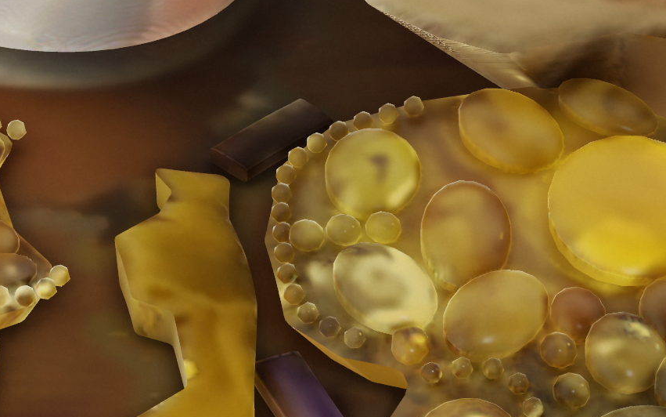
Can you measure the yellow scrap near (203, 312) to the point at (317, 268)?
1.8 cm
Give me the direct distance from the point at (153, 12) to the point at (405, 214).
6.7 cm
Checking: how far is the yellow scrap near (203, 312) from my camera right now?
40.6 cm
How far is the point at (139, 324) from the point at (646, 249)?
7.5 cm
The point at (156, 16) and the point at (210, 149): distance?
2.9 cm
